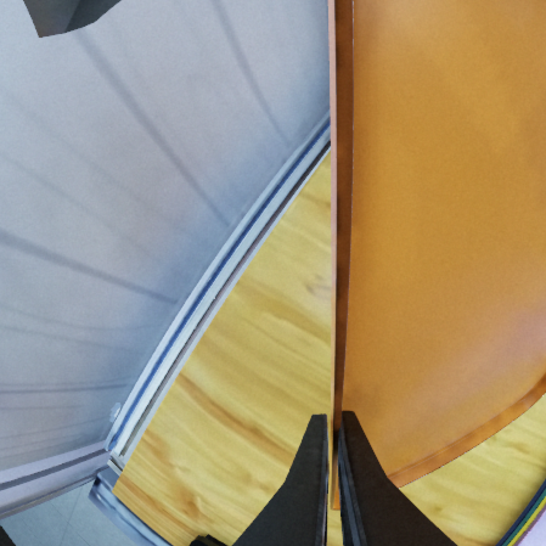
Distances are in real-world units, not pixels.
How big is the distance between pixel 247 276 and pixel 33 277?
0.205m

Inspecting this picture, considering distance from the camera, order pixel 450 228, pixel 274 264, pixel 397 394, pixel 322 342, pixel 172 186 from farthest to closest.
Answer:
pixel 274 264 > pixel 322 342 > pixel 172 186 > pixel 397 394 > pixel 450 228

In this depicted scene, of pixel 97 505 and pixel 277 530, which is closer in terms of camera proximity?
pixel 277 530

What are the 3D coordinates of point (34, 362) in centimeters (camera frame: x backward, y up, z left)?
(-22.2, -8.3, 21.9)

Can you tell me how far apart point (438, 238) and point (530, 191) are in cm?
3.6

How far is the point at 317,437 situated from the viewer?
0.076m

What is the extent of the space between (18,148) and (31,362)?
7.30 inches

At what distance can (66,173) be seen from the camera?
0.563 feet

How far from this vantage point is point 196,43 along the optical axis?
186mm

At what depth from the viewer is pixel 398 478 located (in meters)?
0.183

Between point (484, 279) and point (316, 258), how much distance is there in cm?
23.3

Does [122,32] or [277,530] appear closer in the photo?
[277,530]

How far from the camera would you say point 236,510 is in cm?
28.2

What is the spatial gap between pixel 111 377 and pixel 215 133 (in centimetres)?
30.7

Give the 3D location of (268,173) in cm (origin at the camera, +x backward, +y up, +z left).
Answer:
(-39.6, 13.0, 0.8)

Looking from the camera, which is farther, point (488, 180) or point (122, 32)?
point (122, 32)

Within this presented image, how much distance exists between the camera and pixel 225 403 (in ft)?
1.005

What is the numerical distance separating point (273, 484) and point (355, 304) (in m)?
0.301

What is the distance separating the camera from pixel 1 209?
14.2 cm

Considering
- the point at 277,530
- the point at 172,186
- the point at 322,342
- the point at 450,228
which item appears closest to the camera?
the point at 277,530

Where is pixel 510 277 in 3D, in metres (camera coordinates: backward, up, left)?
(-0.083, -0.003, -0.078)

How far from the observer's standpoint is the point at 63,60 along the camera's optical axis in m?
0.122

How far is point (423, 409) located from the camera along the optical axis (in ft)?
0.399
